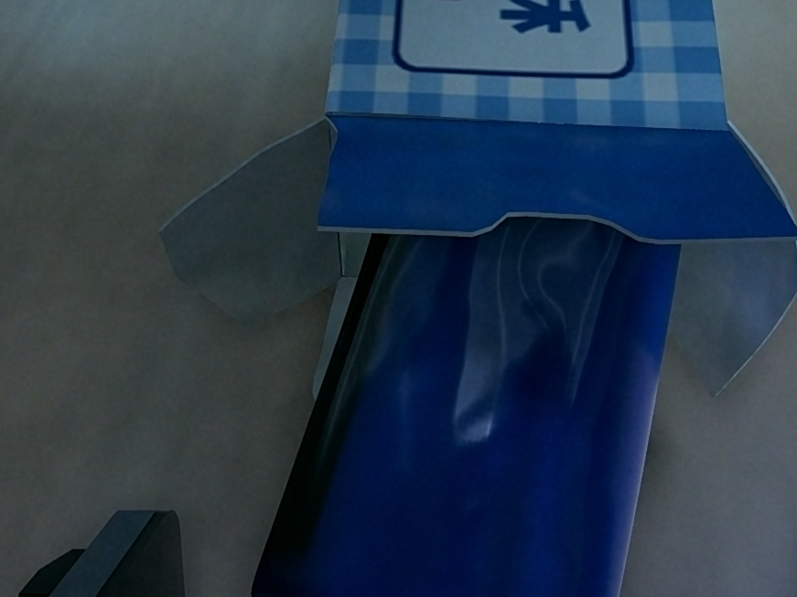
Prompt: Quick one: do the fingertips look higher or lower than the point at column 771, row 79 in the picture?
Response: lower

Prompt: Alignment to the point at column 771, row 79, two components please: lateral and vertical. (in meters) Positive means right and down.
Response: [0.070, -0.062]

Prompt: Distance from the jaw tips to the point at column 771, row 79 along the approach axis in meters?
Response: 0.119

